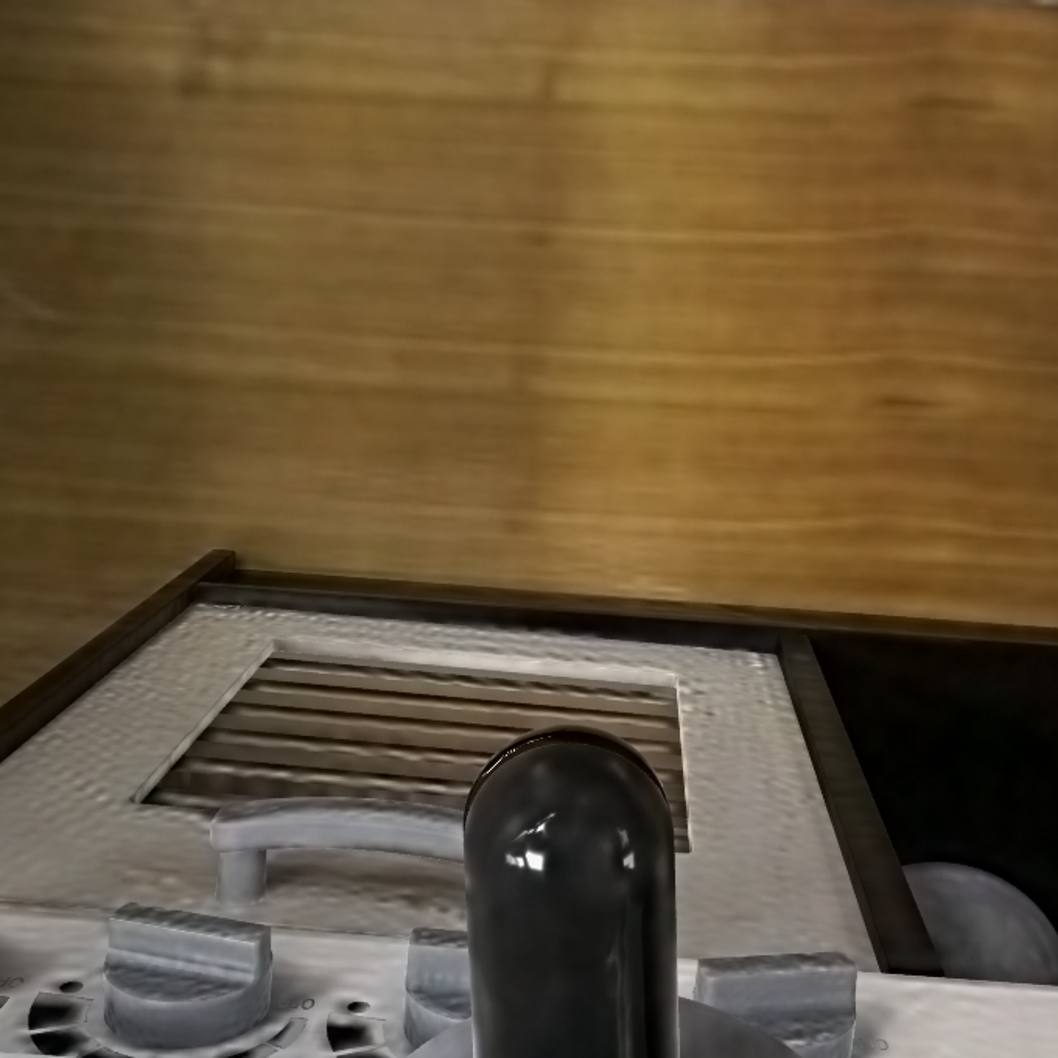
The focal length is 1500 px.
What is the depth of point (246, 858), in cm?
42.3
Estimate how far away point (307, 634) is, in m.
0.699
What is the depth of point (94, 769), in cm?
51.4
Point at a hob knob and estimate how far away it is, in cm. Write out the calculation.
Pixel: (192, 982)
Edges: (104, 971), (270, 988)
Size in pixels = sqrt((270 - 104)**2 + (988 - 971)**2) = 167 px
Actual size ~ 3.9 cm
Depth = focal length * actual size / size in pixels = 1500 * 3.9 / 167 = 35.0 cm
